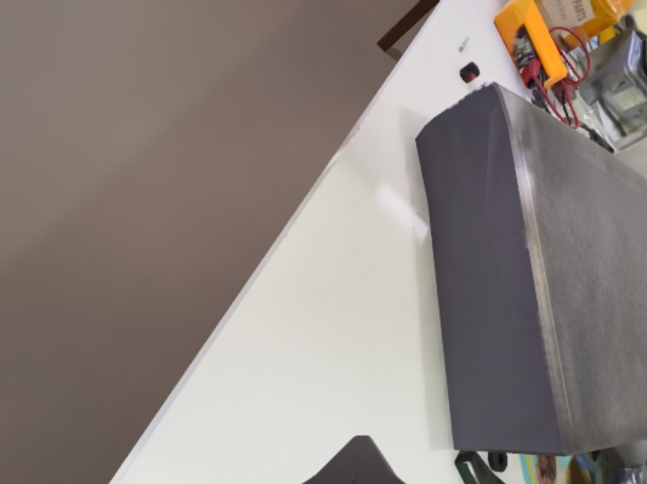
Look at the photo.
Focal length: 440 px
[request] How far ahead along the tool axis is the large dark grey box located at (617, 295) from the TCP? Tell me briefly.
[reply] 24.3 centimeters more.
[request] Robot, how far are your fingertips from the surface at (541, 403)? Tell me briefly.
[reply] approx 19.0 centimeters
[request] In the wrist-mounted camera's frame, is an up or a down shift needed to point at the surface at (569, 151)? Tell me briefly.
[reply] Go up to aim at the surface at (569, 151).
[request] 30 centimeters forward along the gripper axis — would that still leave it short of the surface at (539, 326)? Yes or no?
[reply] No.
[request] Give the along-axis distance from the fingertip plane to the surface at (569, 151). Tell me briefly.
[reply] About 28.6 centimeters along the axis.
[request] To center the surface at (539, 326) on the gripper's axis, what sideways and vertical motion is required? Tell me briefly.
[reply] The gripper should go 10.4 centimeters right and 2.5 centimeters down.
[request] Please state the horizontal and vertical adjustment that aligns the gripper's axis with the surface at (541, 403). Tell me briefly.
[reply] Move 10.1 centimeters right and 6.7 centimeters down.
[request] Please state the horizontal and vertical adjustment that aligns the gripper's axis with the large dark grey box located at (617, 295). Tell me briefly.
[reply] Go 19.4 centimeters right and 2.8 centimeters down.
